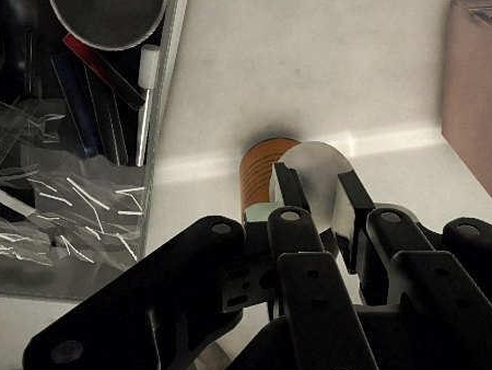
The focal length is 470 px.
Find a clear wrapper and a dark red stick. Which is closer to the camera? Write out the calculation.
Clear wrapper: pixel (12, 236), depth ≈ 25.9 cm
Dark red stick: pixel (88, 51), depth ≈ 22.4 cm
Comparison: 22.4 < 25.9
Closer: dark red stick
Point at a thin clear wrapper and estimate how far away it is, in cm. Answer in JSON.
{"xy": [9, 145], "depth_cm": 23.9}
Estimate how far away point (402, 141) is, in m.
0.286
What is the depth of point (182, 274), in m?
0.101
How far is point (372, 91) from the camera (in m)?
0.271
